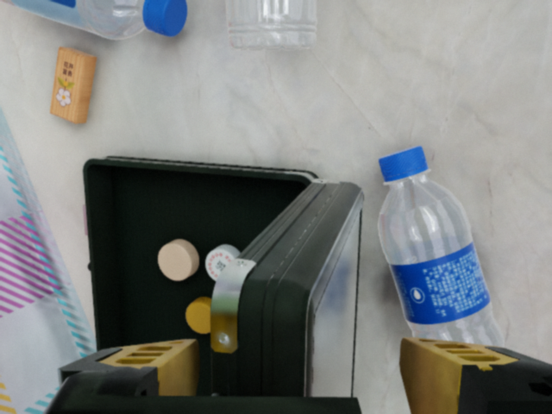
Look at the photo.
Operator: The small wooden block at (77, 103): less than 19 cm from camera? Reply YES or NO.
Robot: NO
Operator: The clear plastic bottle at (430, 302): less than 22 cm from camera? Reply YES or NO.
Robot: NO
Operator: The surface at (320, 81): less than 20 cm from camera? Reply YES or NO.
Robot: NO
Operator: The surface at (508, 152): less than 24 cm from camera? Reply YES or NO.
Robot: NO
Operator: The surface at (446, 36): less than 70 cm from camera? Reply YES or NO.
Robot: YES
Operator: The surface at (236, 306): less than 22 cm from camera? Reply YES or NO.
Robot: YES
